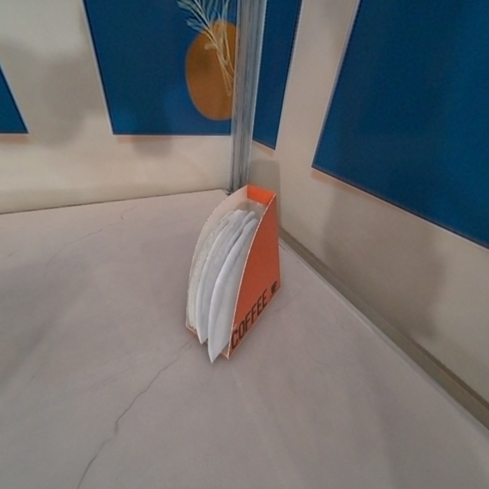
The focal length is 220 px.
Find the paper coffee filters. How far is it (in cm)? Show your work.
Pixel: (202, 311)
Edges: (196, 330), (235, 211)
Apparent size = √((235 − 196)² + (330 − 211)²) = 125 px
Physical size ≈ 13.0 cm
Depth = focal length × physical size / apparent size = 220 × 13.0 / 125 = 22.9 cm
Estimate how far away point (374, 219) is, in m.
0.29
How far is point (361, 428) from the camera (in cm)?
18.5
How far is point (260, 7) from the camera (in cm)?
39.8
